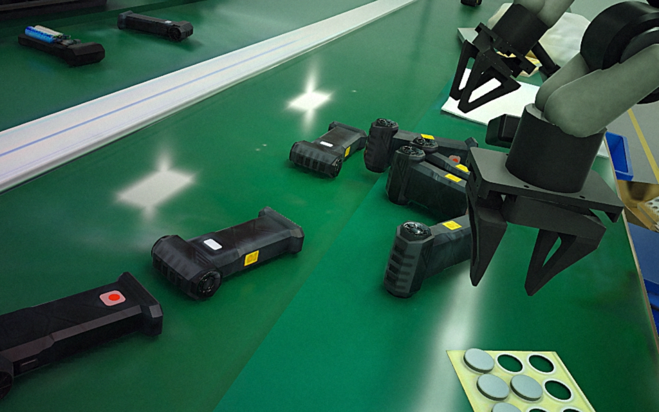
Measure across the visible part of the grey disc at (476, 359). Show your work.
Physical span ≈ 2.7 cm
Edges: (464, 353), (493, 367)
Span in the image = √((493 − 464)² + (367 − 353)²) = 32 px
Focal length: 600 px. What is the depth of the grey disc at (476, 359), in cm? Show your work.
Distance from the camera = focal length × physical span ÷ span in the image = 600 × 2.7 ÷ 32 = 50.6 cm
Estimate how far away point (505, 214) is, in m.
0.427
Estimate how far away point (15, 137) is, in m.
0.757
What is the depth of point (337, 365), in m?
0.496
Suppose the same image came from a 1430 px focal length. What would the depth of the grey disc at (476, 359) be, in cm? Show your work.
Distance from the camera = focal length × physical span ÷ span in the image = 1430 × 2.7 ÷ 32 = 120.7 cm
